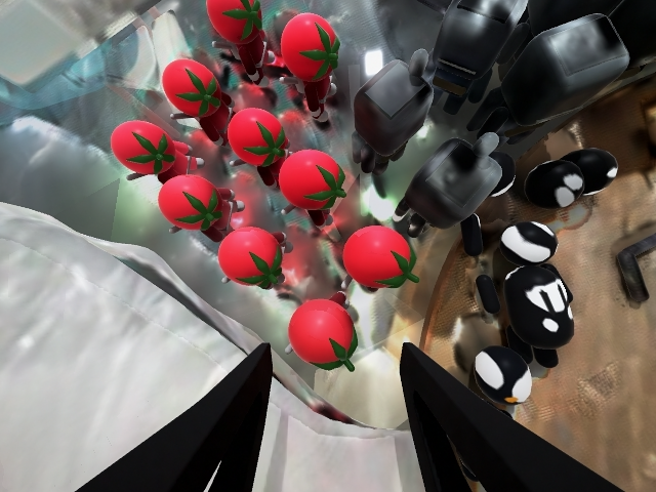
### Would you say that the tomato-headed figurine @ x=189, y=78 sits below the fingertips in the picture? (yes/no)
No.

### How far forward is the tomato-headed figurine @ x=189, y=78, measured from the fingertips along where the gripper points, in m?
0.067 m.

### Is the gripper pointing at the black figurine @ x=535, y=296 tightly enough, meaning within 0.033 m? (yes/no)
No.

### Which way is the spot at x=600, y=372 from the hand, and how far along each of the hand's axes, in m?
0.114 m right, 0.020 m down, 0.010 m forward.

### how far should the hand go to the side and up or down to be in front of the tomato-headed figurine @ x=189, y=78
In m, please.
0.067 m left, 0.099 m up.

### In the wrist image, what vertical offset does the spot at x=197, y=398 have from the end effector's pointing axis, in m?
0.044 m down.

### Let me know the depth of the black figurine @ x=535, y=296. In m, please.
0.098 m.

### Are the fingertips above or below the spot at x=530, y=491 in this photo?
Above.

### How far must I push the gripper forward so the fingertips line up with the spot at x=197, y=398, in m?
0.016 m.

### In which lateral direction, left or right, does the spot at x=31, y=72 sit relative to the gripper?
Left.

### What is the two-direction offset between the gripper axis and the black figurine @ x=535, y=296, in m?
0.078 m right, 0.016 m up.

